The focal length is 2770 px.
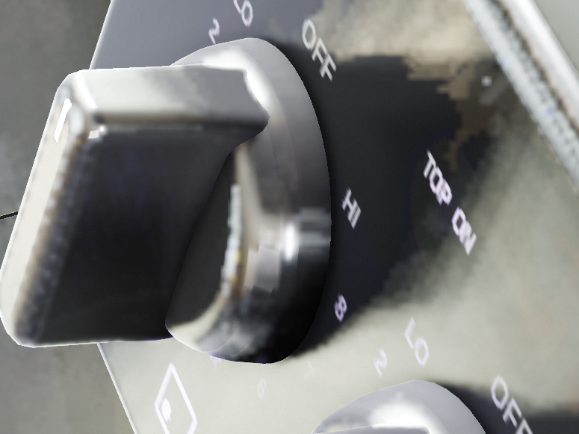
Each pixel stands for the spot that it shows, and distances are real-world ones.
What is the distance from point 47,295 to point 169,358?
51mm

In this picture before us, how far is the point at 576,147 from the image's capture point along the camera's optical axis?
0.355 meters

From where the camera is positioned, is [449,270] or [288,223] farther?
[288,223]

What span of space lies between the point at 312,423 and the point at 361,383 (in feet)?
0.059

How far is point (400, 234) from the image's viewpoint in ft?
1.303

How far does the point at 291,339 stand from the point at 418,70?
56 millimetres

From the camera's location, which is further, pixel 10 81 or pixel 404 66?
pixel 10 81

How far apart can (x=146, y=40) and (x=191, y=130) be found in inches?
2.64

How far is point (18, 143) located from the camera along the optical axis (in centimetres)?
57.3

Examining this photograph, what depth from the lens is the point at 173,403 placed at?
471 mm

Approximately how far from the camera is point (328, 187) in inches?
16.31

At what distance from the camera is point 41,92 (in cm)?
56.5

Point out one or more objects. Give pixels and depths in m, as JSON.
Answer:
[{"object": "stove knob", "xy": [202, 200], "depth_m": 0.420}]

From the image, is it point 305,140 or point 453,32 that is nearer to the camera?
point 453,32

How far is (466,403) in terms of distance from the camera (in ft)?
1.256

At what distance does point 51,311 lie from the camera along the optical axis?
1.405 ft

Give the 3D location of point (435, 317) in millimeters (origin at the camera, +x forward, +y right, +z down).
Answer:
(389, 21, 14)

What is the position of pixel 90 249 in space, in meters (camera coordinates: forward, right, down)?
(0.421, -0.030, 0.005)
